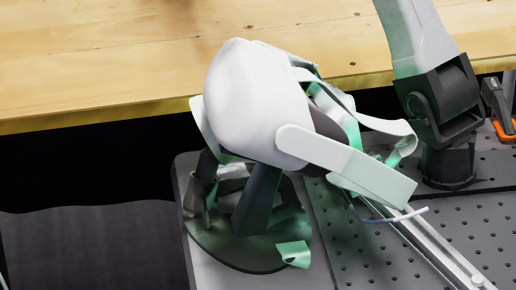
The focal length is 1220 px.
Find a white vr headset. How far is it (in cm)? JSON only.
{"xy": [300, 133], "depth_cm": 125.5}
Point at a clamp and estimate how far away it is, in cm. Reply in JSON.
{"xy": [488, 90], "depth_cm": 155.9}
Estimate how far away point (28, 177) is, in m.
2.74
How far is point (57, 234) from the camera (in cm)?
273.1
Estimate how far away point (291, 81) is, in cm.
130.0
